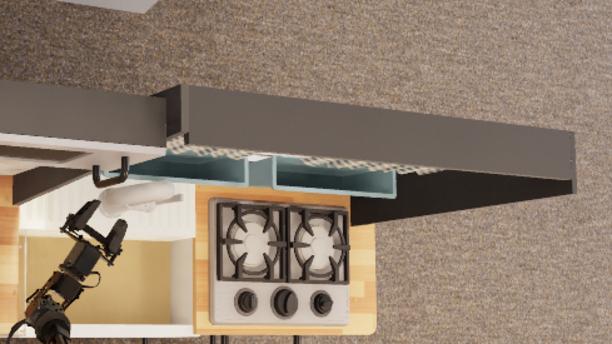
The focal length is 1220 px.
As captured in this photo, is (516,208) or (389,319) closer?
(389,319)

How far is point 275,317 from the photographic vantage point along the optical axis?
2.088 metres

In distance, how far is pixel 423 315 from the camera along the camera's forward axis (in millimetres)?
2988

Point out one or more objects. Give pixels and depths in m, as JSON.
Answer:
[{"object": "microwave door", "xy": [102, 151], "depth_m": 1.419}, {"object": "tap spout", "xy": [118, 194], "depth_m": 1.737}]

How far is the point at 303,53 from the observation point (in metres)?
2.876

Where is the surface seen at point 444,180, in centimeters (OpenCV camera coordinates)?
(22.6, 1.5, 203.0)

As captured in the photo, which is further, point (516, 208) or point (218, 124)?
point (516, 208)

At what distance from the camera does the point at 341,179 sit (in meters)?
2.162

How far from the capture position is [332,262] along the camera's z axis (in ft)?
7.055

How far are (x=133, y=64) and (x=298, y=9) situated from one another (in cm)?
47.4

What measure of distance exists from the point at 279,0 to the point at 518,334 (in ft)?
3.480

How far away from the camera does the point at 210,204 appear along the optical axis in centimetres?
204.5

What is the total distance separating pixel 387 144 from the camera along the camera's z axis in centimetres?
161.5

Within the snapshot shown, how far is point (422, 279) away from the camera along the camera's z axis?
300.1 centimetres

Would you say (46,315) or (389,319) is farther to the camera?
(389,319)

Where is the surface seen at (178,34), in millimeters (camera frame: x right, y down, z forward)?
(-281, -303, 2679)

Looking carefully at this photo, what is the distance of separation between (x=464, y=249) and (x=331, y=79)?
56.4cm

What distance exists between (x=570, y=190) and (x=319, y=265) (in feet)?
1.672
